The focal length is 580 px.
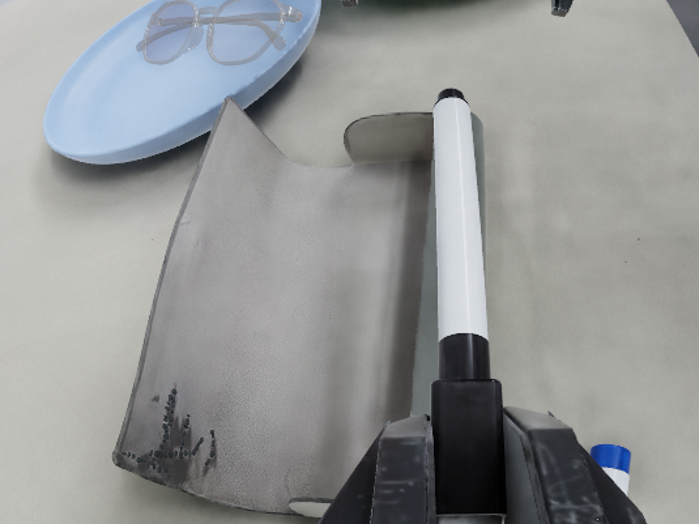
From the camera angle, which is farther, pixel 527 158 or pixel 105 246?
pixel 105 246

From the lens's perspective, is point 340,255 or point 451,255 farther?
point 340,255

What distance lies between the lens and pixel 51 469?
0.212m

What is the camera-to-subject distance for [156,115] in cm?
32.9

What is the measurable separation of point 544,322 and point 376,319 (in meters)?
0.059

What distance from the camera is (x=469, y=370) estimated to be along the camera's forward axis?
97mm

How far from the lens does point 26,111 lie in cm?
41.2

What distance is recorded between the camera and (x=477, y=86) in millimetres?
275

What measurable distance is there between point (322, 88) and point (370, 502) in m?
0.267

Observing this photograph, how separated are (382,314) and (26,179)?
0.277 meters

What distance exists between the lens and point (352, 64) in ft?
1.022

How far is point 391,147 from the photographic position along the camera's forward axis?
246 millimetres

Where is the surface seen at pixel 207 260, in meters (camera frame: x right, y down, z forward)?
(-0.050, -0.001, 0.201)

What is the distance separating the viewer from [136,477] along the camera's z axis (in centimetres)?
19.9

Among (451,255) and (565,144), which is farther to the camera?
(565,144)

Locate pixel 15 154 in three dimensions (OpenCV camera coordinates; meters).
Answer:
(-0.243, -0.085, 0.375)

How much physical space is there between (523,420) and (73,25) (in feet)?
1.868
